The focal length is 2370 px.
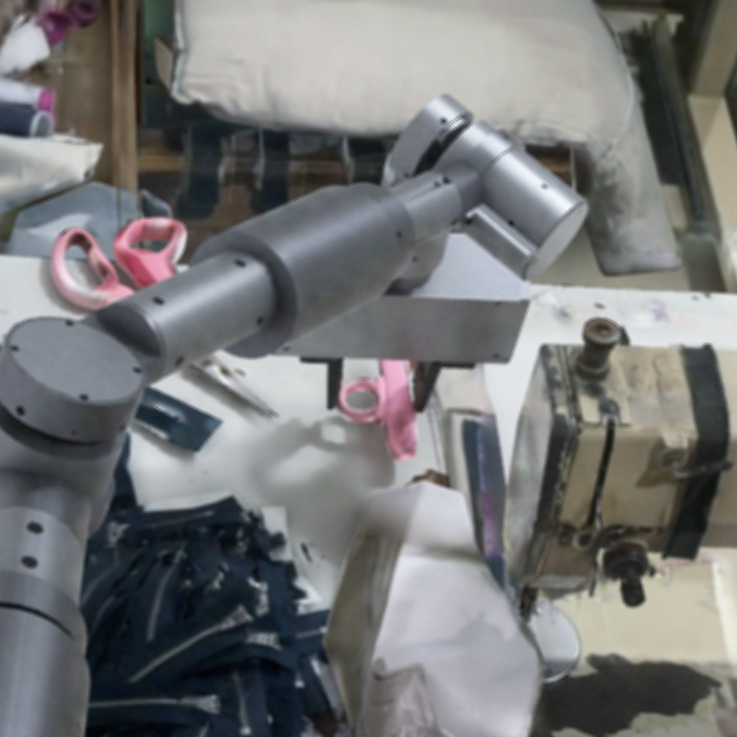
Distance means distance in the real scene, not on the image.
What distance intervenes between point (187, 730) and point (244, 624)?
74mm

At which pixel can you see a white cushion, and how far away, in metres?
(316,51), 2.090 metres

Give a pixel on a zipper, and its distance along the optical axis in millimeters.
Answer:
(165, 420), 1526 millimeters

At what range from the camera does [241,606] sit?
139.2 centimetres

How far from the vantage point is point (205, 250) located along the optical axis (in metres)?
1.069

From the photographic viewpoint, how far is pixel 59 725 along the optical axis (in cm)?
82.9

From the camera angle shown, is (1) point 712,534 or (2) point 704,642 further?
(2) point 704,642

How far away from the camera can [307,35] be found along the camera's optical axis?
82.48 inches

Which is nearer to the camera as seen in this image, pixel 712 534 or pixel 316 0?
pixel 712 534

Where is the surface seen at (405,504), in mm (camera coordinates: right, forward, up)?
(23, 1445, -83)

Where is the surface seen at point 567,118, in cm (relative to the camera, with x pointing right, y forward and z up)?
(18.1, 215.6, 22.7)

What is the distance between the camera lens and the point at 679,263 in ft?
7.452

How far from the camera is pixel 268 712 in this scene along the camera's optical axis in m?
1.373

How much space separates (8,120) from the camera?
210.1cm

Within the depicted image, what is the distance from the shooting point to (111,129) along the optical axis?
2.193m

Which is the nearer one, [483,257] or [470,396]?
[483,257]

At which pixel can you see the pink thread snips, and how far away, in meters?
(387, 416), 1.523 meters

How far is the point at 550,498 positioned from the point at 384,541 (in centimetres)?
16.7

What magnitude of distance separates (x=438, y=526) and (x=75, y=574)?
523 millimetres

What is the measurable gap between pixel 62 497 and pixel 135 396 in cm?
4.9
